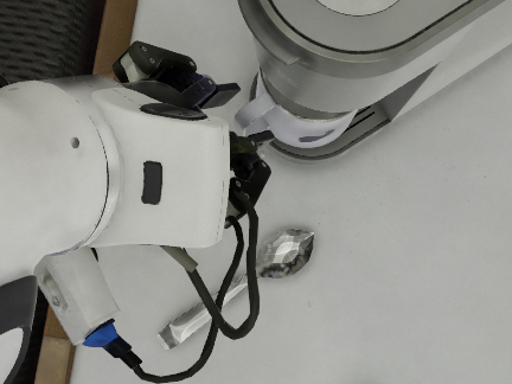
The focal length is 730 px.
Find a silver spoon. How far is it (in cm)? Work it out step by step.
Pixel: (283, 251)
Edge pixels: (285, 229), (285, 277)
Size in the image = 277 − 229 = 48 px
Real size ≈ 4.0 cm
Depth = focal length × real size ÷ size in the image = 730 × 4.0 ÷ 48 = 60.8 cm
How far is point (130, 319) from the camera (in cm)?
63.0
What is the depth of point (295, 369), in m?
0.620
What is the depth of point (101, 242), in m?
0.367
